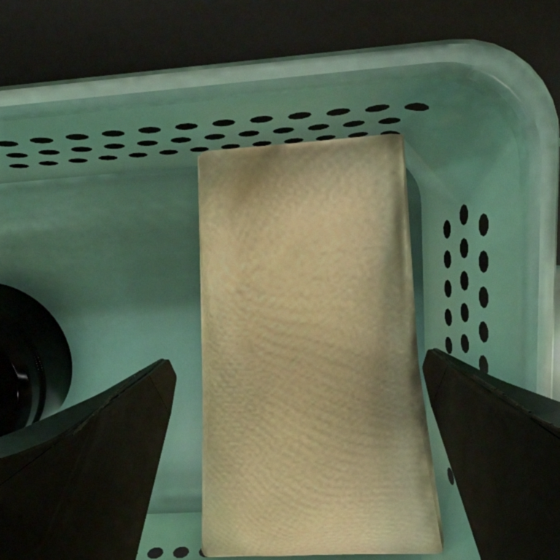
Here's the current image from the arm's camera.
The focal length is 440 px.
Guess how far the point at (285,63) is from the lens. Measure in centimetres. Roughly is fine. Format: JSON
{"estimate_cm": 10}
i need the depth for the point at (449,292)
Measure in centimetres. Roughly is fine. Format: JSON
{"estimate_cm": 17}
Which is the closer of the two, the point at (405,495) or the point at (243,114)? Format: JSON
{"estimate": "point at (243,114)"}
